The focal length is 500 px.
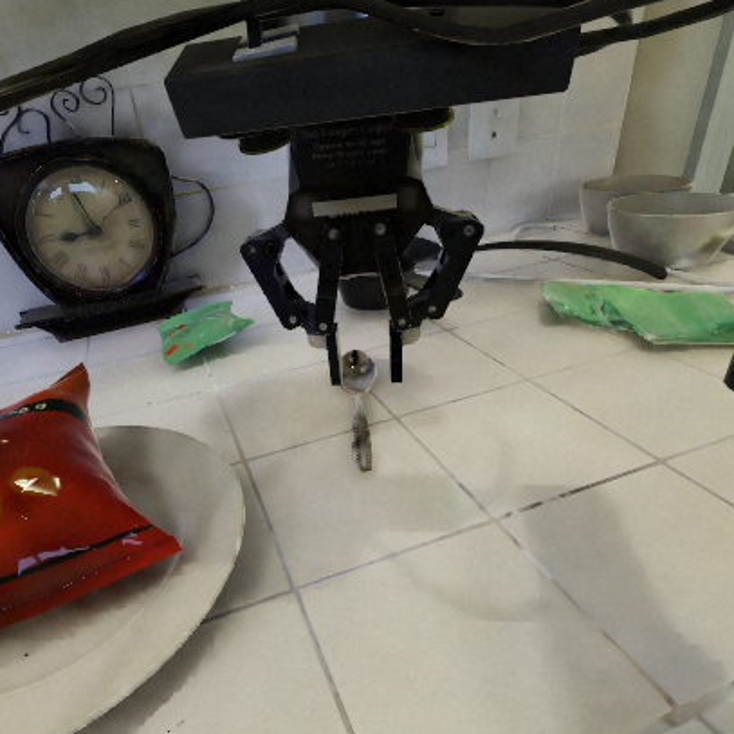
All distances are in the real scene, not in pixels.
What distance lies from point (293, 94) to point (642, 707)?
0.820 ft

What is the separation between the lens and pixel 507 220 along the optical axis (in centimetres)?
78.8

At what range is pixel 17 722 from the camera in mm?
152

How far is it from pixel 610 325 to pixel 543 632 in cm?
32.3

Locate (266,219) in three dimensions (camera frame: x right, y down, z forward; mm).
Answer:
(-134, -182, 630)

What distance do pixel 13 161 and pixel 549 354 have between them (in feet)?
1.697

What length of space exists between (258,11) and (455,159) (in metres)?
0.580

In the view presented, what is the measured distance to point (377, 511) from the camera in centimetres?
27.5

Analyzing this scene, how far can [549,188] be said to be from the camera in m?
0.796

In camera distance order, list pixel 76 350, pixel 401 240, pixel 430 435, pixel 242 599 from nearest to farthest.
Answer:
pixel 242 599 → pixel 401 240 → pixel 430 435 → pixel 76 350

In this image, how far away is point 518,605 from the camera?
22.2 centimetres

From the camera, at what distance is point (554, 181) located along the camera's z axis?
79.5 centimetres

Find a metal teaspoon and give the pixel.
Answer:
(354, 381)

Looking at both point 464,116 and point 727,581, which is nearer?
point 727,581

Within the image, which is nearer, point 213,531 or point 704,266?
point 213,531

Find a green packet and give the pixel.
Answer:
(617, 302)

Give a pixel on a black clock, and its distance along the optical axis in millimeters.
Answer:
[119,208], 495 millimeters

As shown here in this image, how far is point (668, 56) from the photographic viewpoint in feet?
2.615

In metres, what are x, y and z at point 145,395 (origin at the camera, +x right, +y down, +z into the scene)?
(-0.193, 0.026, 0.402)

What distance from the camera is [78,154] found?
47.2 centimetres
